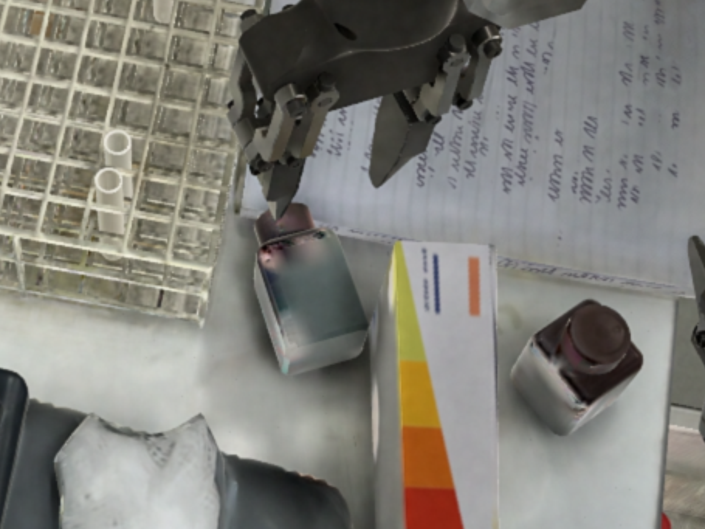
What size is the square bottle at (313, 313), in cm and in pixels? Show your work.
Real size ≈ 6.3 cm
Edges: (288, 234), (330, 364)
Size in the image = sqrt((330 - 288)^2 + (364 - 234)^2) = 137 px
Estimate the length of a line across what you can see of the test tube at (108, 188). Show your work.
Real size ≈ 1.7 cm
Edges: (107, 167), (110, 206)
Size in the image = sqrt((110 - 107)^2 + (206 - 167)^2) = 39 px
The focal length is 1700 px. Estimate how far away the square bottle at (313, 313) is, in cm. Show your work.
Depth = focal length * real size / size in the image = 1700 * 6.3 / 137 = 78.2 cm
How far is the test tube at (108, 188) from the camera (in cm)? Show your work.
Depth = focal length * real size / size in the image = 1700 * 1.7 / 39 = 74.1 cm
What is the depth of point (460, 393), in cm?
67.1
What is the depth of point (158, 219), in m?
0.724
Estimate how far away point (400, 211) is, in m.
0.795
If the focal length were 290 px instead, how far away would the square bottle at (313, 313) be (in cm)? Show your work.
Depth = focal length * real size / size in the image = 290 * 6.3 / 137 = 13.3 cm
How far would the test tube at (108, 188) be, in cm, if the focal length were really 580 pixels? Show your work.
Depth = focal length * real size / size in the image = 580 * 1.7 / 39 = 25.3 cm
